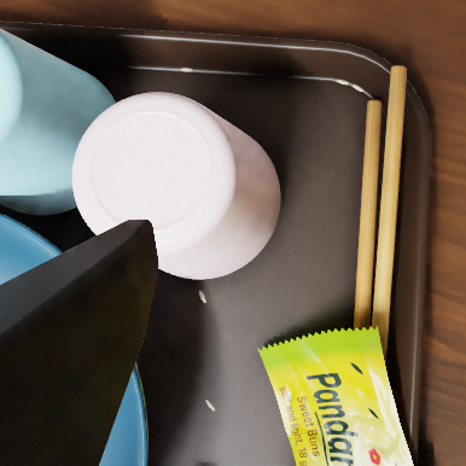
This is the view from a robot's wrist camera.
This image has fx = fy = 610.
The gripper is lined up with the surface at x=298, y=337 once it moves 21 mm to the left and 126 mm down.
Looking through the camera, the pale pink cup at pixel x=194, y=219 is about 205 mm away.
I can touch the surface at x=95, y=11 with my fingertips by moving 127 mm to the left, 7 mm up and 225 mm forward.
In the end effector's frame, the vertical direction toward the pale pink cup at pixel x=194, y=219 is down.
